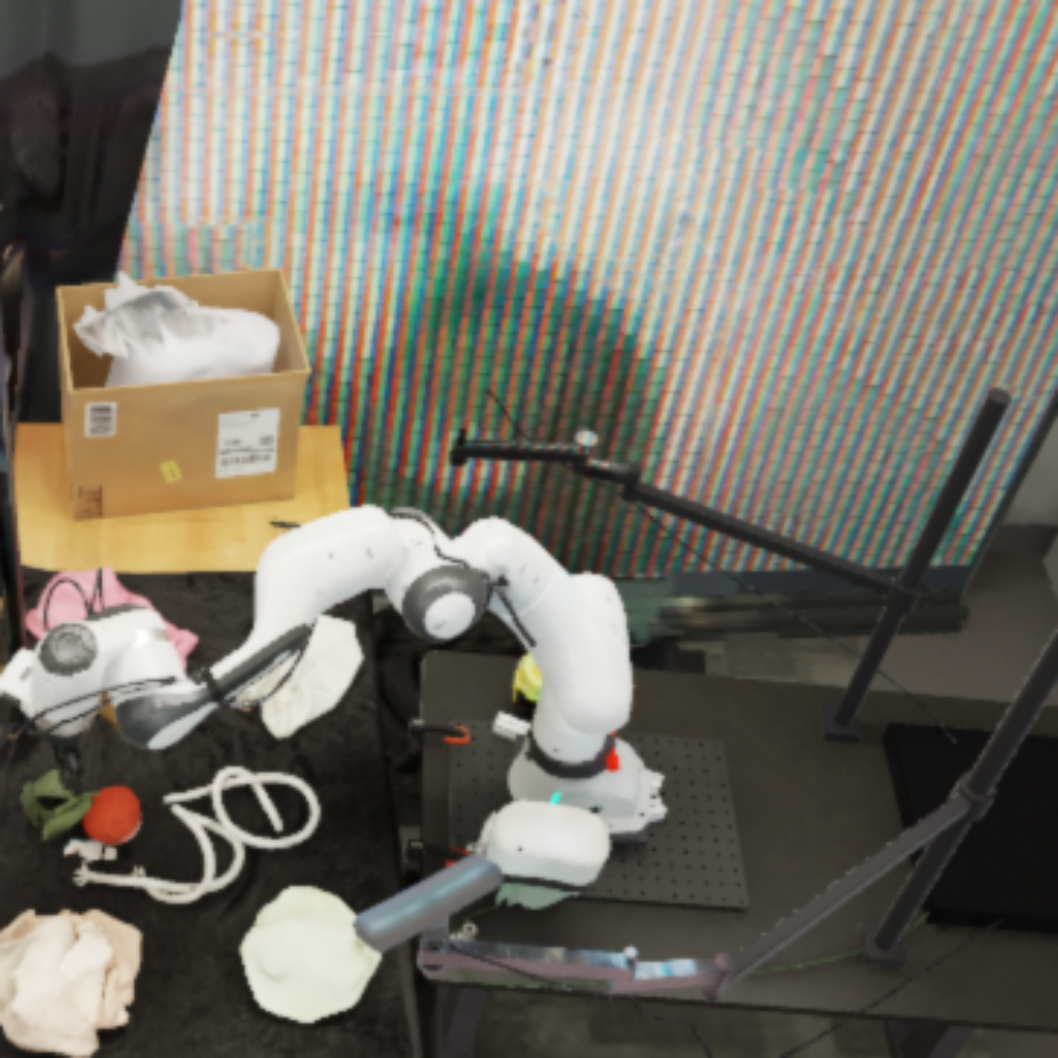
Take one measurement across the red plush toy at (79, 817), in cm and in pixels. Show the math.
Actual size ≈ 17.4 cm
Edge pixels: (23, 804), (136, 832)
Size in pixels = √((136 − 23)² + (832 − 804)²) = 116 px
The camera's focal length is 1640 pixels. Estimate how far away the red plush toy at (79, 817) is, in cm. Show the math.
Depth = focal length × actual size ÷ size in pixels = 1640 × 17.4 ÷ 116 = 246.0 cm
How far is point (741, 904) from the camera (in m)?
2.493
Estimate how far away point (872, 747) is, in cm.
276.0
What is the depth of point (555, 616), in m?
2.228
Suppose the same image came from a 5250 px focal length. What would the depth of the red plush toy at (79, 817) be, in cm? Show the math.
Depth = focal length × actual size ÷ size in pixels = 5250 × 17.4 ÷ 116 = 787.5 cm
